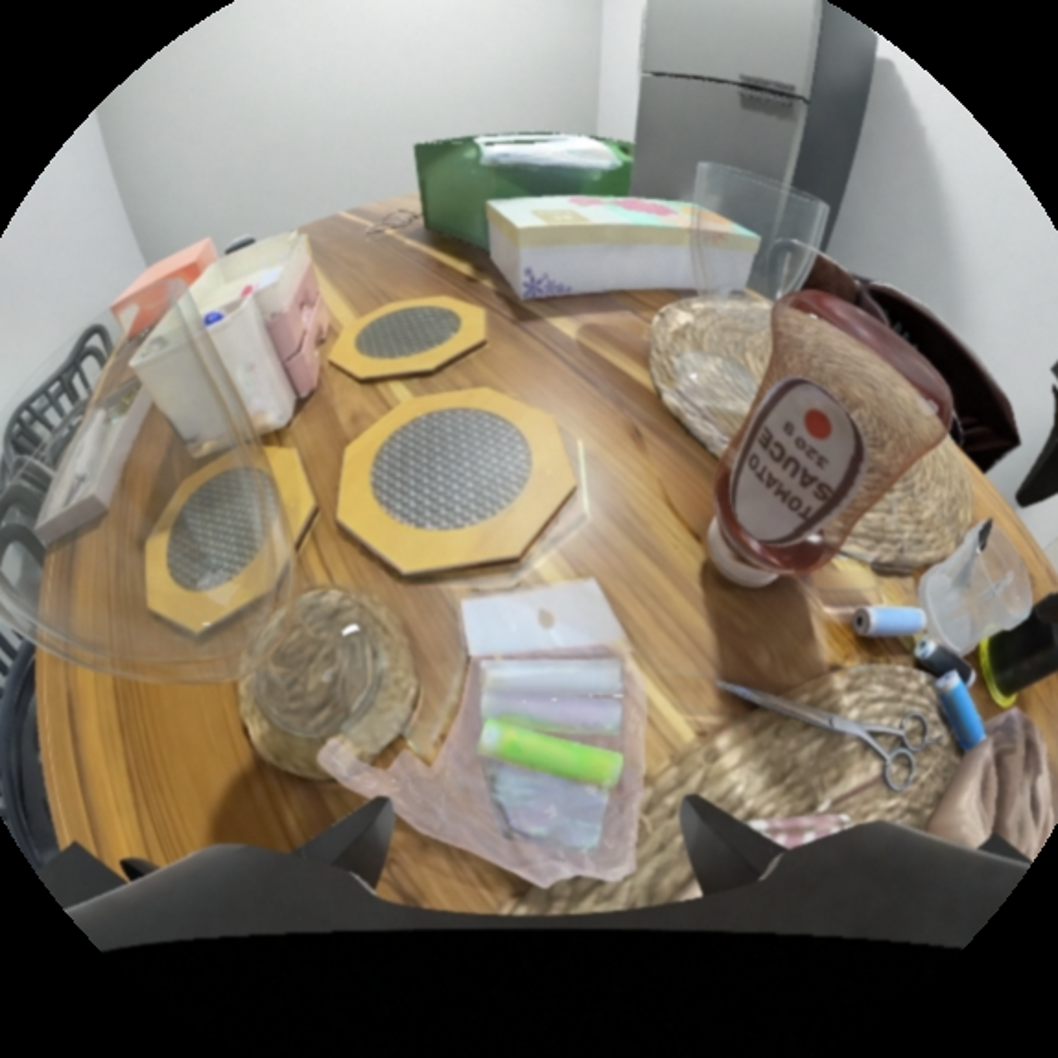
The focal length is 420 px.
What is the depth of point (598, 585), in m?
0.192
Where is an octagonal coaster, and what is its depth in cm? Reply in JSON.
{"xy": [408, 487], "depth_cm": 22.5}
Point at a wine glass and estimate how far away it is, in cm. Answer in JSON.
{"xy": [87, 493], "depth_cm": 3.5}
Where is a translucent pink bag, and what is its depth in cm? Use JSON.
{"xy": [544, 760], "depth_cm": 13.2}
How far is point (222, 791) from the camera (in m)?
0.132
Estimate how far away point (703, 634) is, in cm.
18.3
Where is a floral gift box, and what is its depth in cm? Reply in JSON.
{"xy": [599, 273], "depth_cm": 35.9}
